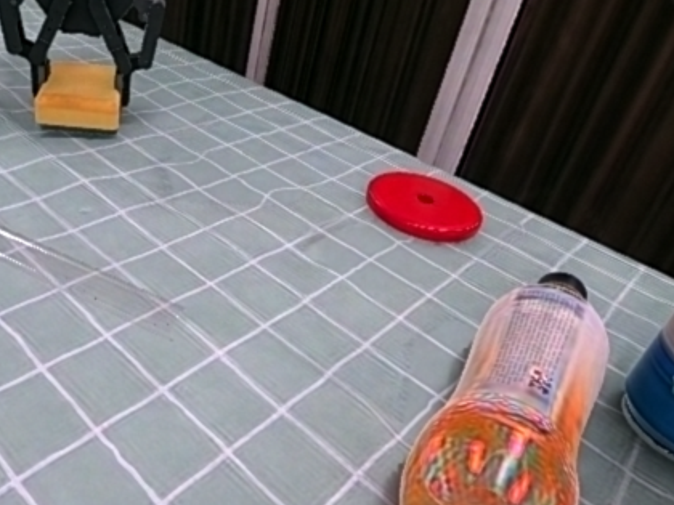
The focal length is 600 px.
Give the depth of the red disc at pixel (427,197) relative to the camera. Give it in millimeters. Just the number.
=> 519
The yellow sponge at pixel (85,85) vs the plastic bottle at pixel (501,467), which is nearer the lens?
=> plastic bottle
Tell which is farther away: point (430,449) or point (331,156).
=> point (331,156)
